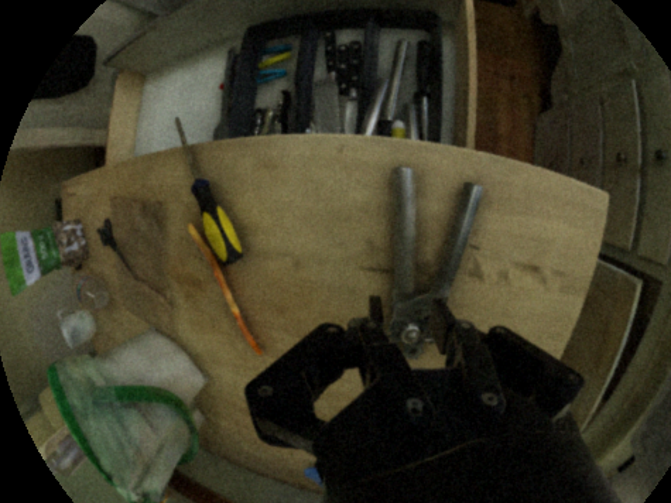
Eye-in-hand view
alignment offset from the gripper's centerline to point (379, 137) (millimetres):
15 left and 124 up
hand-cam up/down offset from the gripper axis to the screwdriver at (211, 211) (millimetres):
66 up
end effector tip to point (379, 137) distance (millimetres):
141
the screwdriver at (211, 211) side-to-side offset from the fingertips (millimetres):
176 left
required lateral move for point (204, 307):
left
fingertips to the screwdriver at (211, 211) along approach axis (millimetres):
65
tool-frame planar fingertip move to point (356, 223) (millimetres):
34 left and 49 up
